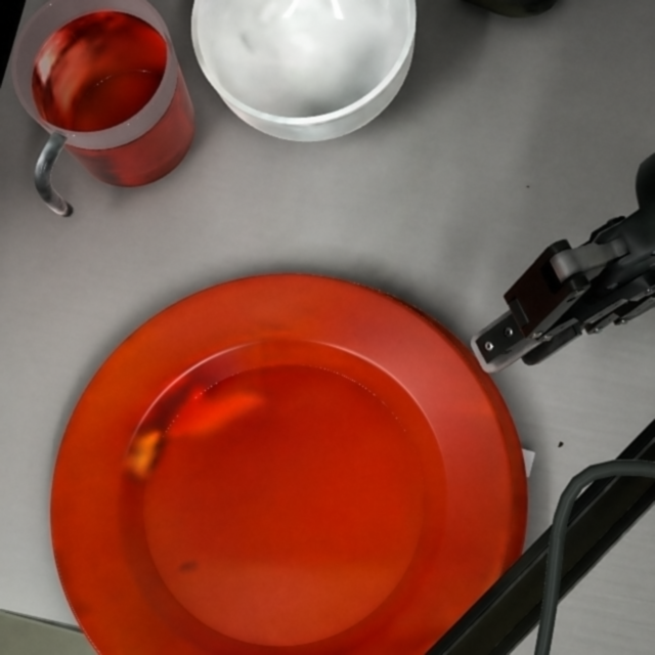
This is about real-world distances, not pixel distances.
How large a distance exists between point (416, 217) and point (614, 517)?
41.8cm

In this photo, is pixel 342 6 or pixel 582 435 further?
pixel 342 6

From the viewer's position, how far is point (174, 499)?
2.910 feet

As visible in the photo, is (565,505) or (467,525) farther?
(467,525)

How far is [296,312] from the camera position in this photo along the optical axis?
0.895 meters

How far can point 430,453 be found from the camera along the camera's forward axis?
2.856 ft

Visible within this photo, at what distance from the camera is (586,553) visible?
52.1 cm

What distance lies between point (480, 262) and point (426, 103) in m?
0.107

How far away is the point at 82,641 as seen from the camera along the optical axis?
71.81 inches

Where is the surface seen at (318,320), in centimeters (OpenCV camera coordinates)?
(-0.5, -0.4, 89.2)

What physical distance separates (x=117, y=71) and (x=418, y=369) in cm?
27.8

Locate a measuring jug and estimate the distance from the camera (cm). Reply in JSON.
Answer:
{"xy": [73, 83], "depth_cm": 95.7}

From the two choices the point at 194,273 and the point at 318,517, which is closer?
the point at 318,517

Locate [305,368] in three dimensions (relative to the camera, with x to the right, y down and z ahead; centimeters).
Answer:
(-1.3, 2.4, 89.8)

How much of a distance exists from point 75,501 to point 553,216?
324 millimetres

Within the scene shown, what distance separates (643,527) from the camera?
869 mm

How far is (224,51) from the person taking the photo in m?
0.945

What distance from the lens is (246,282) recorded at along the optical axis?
2.949 ft
